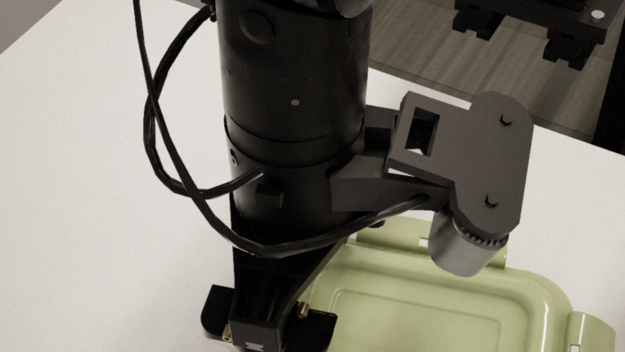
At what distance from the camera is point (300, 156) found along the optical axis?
0.384 m

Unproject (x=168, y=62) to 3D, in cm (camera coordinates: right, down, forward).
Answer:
(-6.0, -4.7, 41.8)

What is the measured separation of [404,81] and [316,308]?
0.235 m

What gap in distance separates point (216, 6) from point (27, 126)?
0.354 metres

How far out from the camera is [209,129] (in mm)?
666

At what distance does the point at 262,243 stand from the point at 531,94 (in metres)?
1.403

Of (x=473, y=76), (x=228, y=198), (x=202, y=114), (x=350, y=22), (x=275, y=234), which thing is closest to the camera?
(x=350, y=22)

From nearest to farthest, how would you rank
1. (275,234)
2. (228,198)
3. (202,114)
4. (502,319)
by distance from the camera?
(275,234) → (502,319) → (228,198) → (202,114)

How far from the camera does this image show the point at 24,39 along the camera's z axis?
732 millimetres

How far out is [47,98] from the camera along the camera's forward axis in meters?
0.690

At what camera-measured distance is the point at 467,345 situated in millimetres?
493

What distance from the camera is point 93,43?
2.386ft

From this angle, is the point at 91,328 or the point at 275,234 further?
the point at 91,328

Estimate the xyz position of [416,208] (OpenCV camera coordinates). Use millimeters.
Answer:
(42, 13, 406)

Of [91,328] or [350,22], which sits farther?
[91,328]

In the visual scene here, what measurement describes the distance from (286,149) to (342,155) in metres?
0.025

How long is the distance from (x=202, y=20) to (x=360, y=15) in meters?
0.093

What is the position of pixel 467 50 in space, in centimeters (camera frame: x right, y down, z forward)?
(28.3, -23.0, 184.0)

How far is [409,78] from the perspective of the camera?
1.793 m

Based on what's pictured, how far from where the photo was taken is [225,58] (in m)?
0.367

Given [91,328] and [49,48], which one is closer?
[91,328]

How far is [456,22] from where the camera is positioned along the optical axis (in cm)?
75.5

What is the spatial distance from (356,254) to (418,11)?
4.758 ft
